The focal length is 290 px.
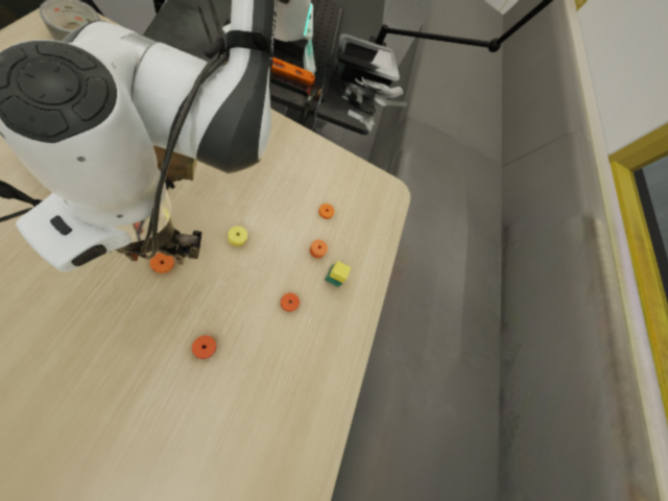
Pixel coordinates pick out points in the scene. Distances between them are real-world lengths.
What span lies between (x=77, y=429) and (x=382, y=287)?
55.0 centimetres

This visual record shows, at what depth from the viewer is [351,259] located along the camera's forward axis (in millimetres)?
666

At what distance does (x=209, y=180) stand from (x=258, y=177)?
10.0 cm

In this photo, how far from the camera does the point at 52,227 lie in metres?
0.302

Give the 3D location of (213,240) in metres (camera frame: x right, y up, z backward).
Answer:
(-0.233, 0.019, -0.586)

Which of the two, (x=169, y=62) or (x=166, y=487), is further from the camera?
(x=166, y=487)

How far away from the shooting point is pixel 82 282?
1.631ft

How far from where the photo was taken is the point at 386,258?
27.46 inches

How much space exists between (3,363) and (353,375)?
0.524 meters

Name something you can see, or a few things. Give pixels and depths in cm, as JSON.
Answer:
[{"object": "orange bar", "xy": [305, 77], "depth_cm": 80.8}]

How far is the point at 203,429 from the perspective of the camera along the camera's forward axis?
47.4 cm

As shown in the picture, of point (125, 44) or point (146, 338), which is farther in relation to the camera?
point (146, 338)

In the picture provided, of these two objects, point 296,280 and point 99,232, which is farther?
point 296,280

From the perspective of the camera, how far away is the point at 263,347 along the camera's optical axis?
1.785 ft

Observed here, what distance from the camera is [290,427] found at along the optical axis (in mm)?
511

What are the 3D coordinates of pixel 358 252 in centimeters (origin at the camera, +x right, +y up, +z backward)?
(5.8, -0.4, -67.9)

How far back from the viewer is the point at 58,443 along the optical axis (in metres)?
0.422

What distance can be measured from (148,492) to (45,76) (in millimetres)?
514
